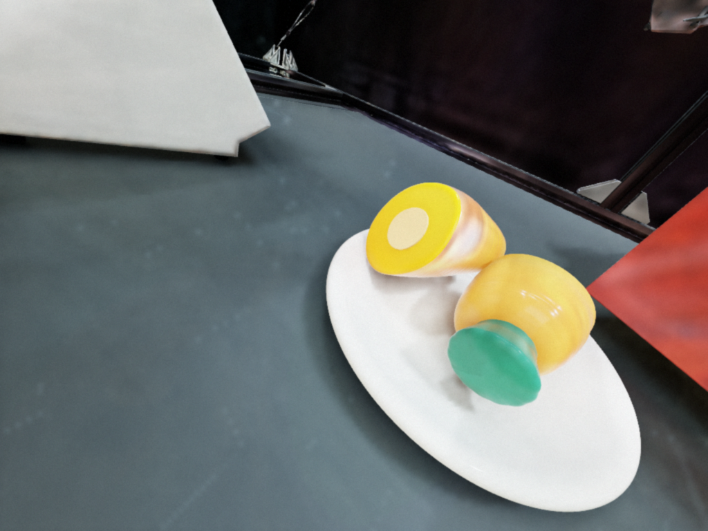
### the depth at the surface at <281, 182>?
0.142 m, roughly.

### The surface at <312, 380> and the surface at <557, 84>: which is further from the camera?
The surface at <557, 84>.

### Say the depth of the surface at <194, 20>.
0.098 m from the camera.

### How far does the surface at <486, 238> lie from the point of view of this shot?
Roughly 0.080 m.

### Give me the direct distance from the surface at <312, 380> to the surface at <659, 507>.
roughly 0.094 m

### At what distance from the camera does the surface at <659, 507> appear?
Maybe 0.064 m.

### How far is the surface at <194, 20> away from the surface at <486, 238>?
~0.138 m

### The surface at <281, 182> to the surface at <557, 84>, how far?
Approximately 0.372 m.

